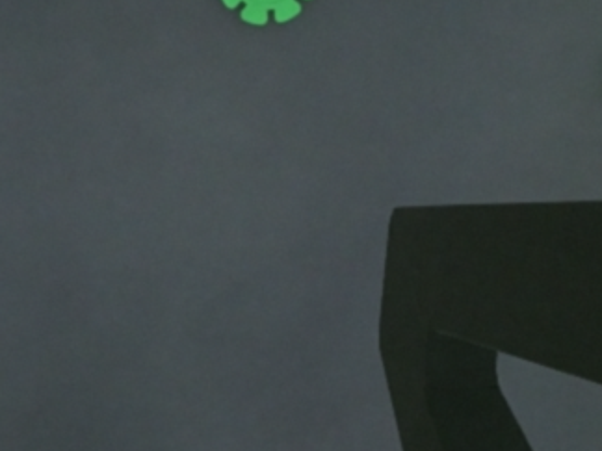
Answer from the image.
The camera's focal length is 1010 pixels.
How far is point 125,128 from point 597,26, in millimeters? approx 156 mm
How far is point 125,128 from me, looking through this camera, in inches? I'd say 13.0 in.
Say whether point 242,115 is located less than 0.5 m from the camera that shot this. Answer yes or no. Yes
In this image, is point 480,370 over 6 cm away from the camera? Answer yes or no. Yes
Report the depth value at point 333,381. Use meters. 0.375 m or so.
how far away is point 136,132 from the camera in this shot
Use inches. About 13.0 in from the camera.
